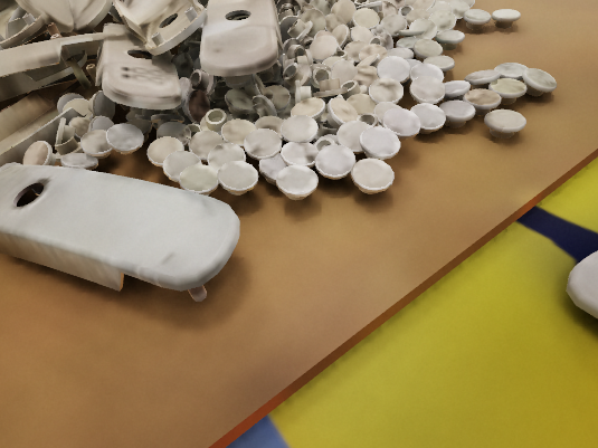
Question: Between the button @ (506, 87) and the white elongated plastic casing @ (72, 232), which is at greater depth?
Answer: button

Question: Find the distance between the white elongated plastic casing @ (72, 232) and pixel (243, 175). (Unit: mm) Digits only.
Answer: 44

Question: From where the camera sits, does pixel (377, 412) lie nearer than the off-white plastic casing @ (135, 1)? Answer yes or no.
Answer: Yes

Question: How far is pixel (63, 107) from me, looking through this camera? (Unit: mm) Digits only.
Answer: 160

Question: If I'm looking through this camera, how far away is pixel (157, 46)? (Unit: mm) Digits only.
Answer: 141

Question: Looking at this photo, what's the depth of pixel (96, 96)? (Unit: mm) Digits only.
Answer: 152

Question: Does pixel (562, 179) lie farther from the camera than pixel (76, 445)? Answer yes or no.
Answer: Yes

